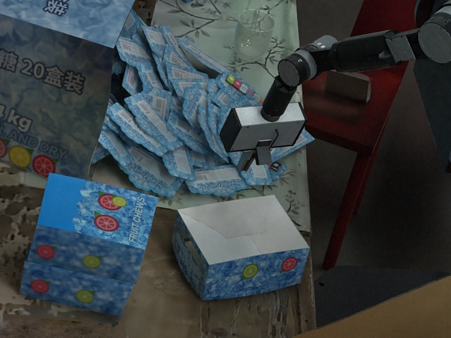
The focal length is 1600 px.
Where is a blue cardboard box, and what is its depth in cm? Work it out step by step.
Position in the image: (214, 268)
Edge pixels: (176, 258), (302, 237)
Apparent size = √((302 - 176)² + (258 - 237)²) = 128 px
Physical size ≈ 24.5 cm
Depth = focal length · physical size / apparent size = 1600 · 24.5 / 128 = 306.2 cm
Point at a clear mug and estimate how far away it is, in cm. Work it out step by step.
Position in the image: (260, 23)
Edge pixels: (245, 60), (259, 10)
Apparent size = √((259 - 245)² + (60 - 10)²) = 52 px
Physical size ≈ 11.8 cm
Depth = focal length · physical size / apparent size = 1600 · 11.8 / 52 = 363.1 cm
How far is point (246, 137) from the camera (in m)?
2.947
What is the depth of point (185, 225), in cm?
303.4
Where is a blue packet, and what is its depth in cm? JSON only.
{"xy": [123, 47], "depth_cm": 333.5}
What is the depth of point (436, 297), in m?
2.567
